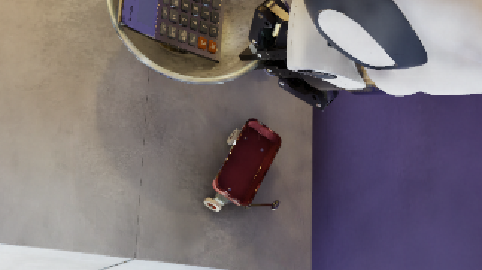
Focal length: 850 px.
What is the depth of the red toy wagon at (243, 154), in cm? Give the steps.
True size ≈ 9.4 cm
Endpoints: (241, 205), (245, 123)
Size in pixels = √((245 − 241)² + (205 − 123)²) = 82 px
Depth = focal length × true size ÷ size in pixels = 850 × 9.4 ÷ 82 = 97.4 cm
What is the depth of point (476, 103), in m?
0.837
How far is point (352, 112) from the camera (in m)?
1.052
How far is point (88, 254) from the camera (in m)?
0.934
